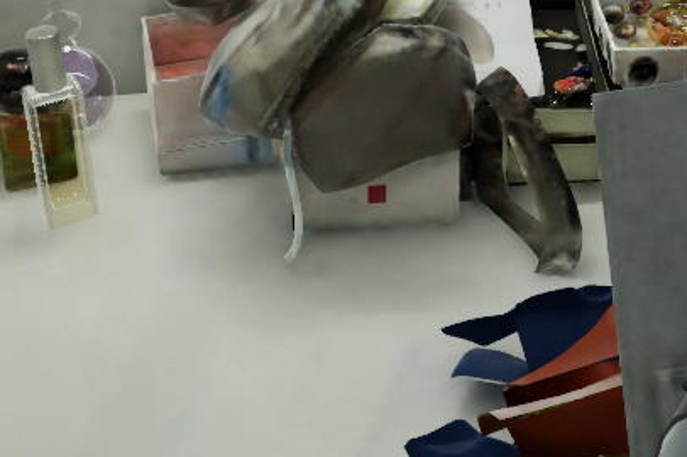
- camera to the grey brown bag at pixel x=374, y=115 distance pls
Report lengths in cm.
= 90.7
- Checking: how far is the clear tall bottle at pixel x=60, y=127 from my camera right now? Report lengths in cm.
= 95.7
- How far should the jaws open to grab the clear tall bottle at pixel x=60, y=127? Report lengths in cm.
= 3.2
